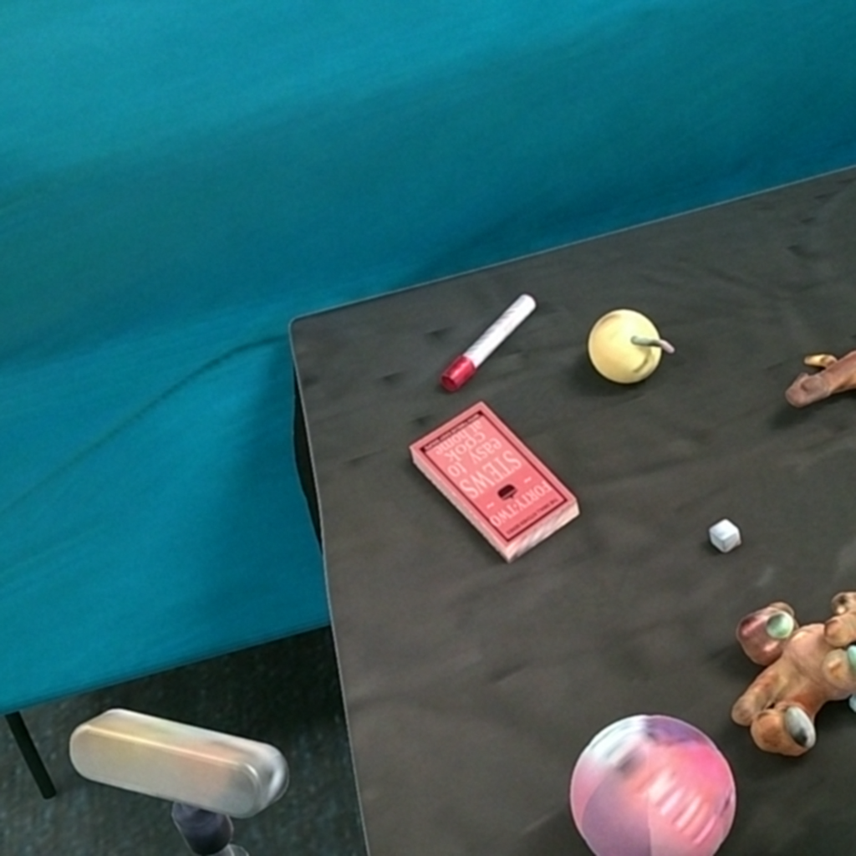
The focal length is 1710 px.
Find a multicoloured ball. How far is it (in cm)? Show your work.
Location: (669, 810)
Endpoints: (571, 785), (733, 785)
Size in the image = 733 - 571 = 162 px
Physical size ~ 10.9 cm
Depth = focal length * physical size / size in the image = 1710 * 10.9 / 162 = 115.1 cm
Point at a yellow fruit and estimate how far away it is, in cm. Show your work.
Location: (634, 342)
Endpoints: (599, 320), (649, 373)
Size in the image = sqrt((649 - 599)**2 + (373 - 320)**2) = 73 px
Physical size ~ 6.6 cm
Depth = focal length * physical size / size in the image = 1710 * 6.6 / 73 = 154.6 cm
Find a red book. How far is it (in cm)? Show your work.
Location: (481, 466)
Endpoints: (461, 511), (527, 449)
Size in the image = sqrt((527 - 461)**2 + (511 - 449)**2) = 91 px
Physical size ~ 8.2 cm
Depth = focal length * physical size / size in the image = 1710 * 8.2 / 91 = 154.1 cm
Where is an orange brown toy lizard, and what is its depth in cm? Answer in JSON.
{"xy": [837, 381], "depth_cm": 147.8}
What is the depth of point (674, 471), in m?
1.475
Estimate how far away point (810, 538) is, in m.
1.385
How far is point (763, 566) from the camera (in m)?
1.374
